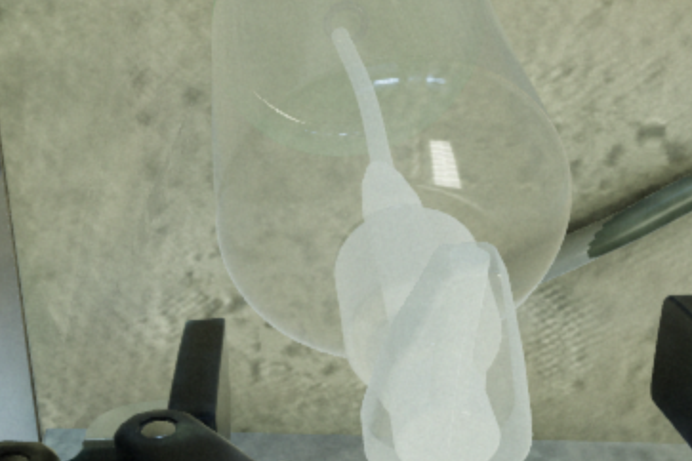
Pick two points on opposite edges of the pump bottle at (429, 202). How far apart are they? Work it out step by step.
Physical size ≈ 6.9 cm
Opposite edges: (215, 202), (571, 202)
Size in the image = 571 - 215 = 356 px
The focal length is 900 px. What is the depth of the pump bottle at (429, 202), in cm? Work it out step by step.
Distance = focal length · physical size / size in the image = 900 · 6.9 / 356 = 17.4 cm
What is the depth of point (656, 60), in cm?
28.0
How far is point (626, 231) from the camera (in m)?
0.303
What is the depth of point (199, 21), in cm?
26.9
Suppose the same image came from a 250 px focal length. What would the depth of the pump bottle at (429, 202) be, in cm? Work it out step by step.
Distance = focal length · physical size / size in the image = 250 · 6.9 / 356 = 4.8 cm
